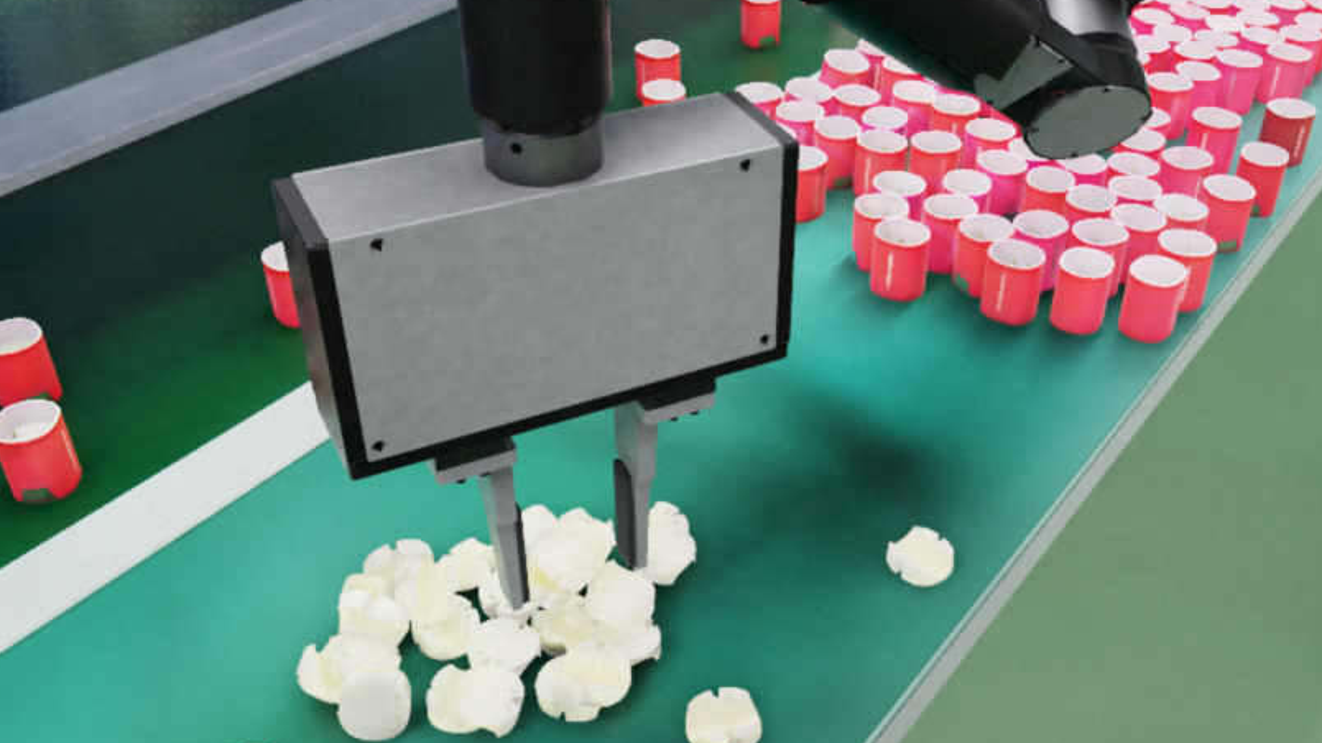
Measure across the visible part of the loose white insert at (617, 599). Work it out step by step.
True size ~ 2.7 cm
Endpoints: (590, 588), (652, 614)
Size in the image = sqrt((652 - 590)**2 + (614 - 588)**2) = 67 px
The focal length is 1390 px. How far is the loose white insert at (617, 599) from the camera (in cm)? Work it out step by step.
Distance from the camera = focal length * true size / size in the image = 1390 * 2.7 / 67 = 56.0 cm
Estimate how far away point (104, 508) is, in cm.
60.2
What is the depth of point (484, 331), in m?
0.415
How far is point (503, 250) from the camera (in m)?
0.403
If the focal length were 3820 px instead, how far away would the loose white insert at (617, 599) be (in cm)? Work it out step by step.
Distance from the camera = focal length * true size / size in the image = 3820 * 2.7 / 67 = 153.9 cm
